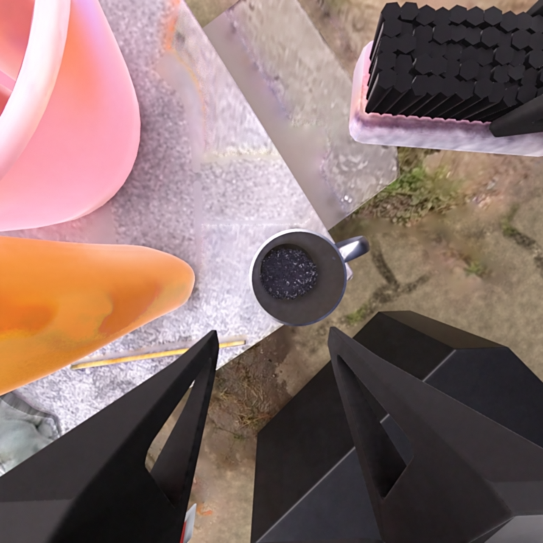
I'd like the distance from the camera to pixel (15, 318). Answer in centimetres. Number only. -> 7
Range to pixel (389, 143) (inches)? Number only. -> 5
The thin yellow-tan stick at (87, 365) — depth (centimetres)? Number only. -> 25
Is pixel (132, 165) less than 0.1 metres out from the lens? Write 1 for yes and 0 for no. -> 0
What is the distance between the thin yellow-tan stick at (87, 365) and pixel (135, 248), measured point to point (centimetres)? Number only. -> 19
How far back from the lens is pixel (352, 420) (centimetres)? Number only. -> 8
